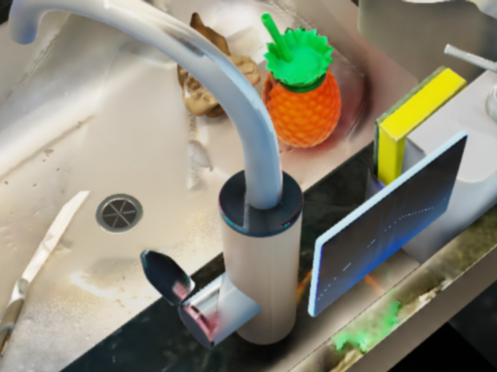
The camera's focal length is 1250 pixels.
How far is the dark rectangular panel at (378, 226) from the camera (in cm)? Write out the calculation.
Physical size ≈ 12.0 cm
Edges: (310, 281), (460, 161)
Apparent size = √((460 − 310)² + (281 − 161)²) = 192 px
Distance from the camera = focal length × physical size ÷ apparent size = 1250 × 12.0 ÷ 192 = 78.1 cm
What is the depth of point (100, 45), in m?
1.283
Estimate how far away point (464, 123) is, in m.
0.924
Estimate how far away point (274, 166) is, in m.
0.798
